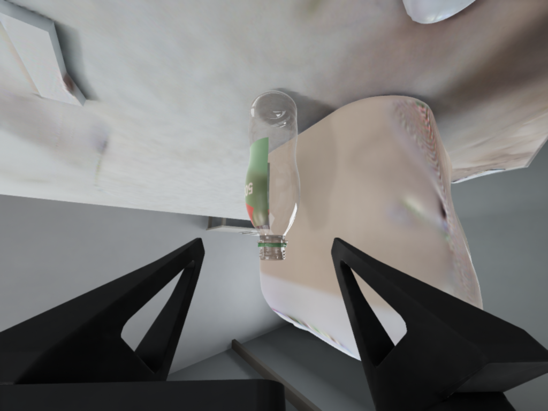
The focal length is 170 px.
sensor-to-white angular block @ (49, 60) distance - 15.2 centimetres
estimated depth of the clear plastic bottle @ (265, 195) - 15.7 centimetres
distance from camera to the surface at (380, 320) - 14.5 centimetres
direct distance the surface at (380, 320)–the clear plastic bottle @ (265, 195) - 15.1 centimetres
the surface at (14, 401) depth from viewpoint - 3.0 centimetres
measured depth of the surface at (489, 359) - 3.6 centimetres
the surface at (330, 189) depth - 19.7 centimetres
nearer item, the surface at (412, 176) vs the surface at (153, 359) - the surface at (153, 359)
